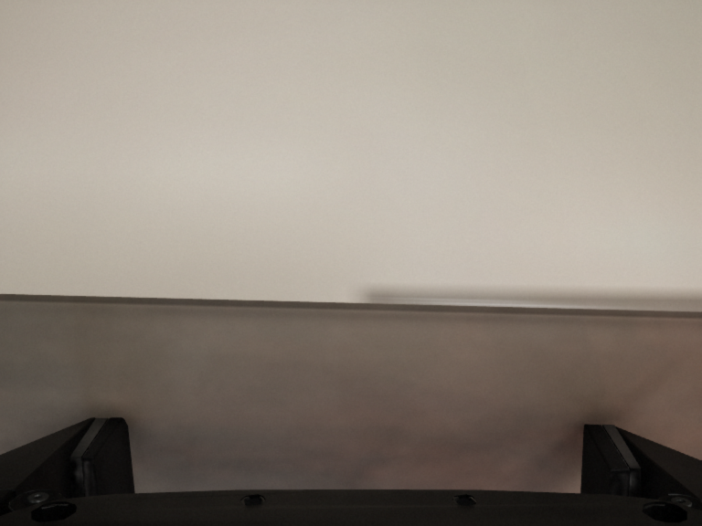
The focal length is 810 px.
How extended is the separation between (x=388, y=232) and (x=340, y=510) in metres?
0.070

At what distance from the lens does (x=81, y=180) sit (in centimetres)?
14.7

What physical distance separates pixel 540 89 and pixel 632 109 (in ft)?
0.062

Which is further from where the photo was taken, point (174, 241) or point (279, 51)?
point (279, 51)

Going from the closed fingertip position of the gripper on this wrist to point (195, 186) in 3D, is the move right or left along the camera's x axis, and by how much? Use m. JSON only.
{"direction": "left", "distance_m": 0.029}

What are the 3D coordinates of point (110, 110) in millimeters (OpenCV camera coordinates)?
(-47, -30, 159)

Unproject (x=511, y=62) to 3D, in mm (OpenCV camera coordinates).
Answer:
(35, -43, 174)

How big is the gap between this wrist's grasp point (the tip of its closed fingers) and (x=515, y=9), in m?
0.107

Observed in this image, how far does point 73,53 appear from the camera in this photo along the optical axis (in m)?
0.170

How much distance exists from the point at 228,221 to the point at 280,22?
0.060 m

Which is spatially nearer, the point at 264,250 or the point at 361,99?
the point at 264,250

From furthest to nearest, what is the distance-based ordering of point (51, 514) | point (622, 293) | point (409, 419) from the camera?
1. point (409, 419)
2. point (622, 293)
3. point (51, 514)

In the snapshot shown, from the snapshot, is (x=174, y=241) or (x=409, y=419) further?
(x=409, y=419)

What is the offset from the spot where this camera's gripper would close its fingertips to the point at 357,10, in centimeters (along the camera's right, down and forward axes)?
(0.0, -10.0, 0.1)

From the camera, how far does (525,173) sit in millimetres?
153

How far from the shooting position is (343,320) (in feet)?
0.446

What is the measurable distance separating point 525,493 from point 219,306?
6.6cm

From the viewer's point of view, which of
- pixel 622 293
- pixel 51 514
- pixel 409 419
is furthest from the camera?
pixel 409 419

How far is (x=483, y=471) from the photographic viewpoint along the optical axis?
18.2 cm

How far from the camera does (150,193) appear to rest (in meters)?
0.145

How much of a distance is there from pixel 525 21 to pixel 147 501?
5.62 inches

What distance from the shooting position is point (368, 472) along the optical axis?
182 millimetres

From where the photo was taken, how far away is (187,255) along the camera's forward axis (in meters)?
0.137

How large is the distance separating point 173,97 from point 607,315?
0.093 m

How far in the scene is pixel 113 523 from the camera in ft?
0.252

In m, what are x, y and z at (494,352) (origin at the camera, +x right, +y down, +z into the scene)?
(0.026, 0.016, 0.143)
